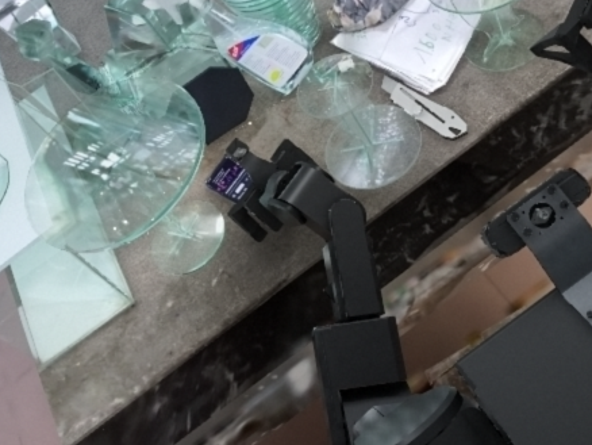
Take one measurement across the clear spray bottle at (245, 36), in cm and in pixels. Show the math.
Actual size ≈ 8.6 cm
Endpoints: (230, 61), (258, 18)
Apparent size = √((258 − 230)² + (61 − 18)²) = 51 px
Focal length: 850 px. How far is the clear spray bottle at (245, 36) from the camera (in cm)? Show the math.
Depth = focal length × actual size / apparent size = 850 × 8.6 / 51 = 143.3 cm
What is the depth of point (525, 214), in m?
0.692
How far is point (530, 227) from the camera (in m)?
0.689
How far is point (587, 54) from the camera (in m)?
0.926
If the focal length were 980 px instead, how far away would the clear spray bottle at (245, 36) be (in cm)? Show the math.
Depth = focal length × actual size / apparent size = 980 × 8.6 / 51 = 165.3 cm
